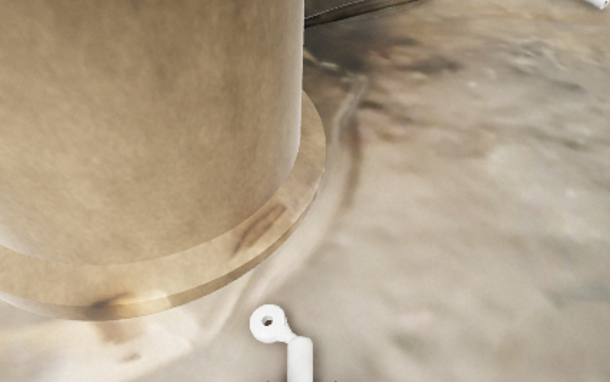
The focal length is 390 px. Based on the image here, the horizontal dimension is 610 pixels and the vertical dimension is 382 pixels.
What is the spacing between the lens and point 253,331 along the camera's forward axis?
0.232 m

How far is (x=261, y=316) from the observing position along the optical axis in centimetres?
23.8

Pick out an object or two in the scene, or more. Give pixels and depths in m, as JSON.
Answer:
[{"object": "white connector", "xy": [299, 359], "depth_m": 0.215}]

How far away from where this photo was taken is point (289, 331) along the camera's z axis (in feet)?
0.759

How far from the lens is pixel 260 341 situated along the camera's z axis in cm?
23.4
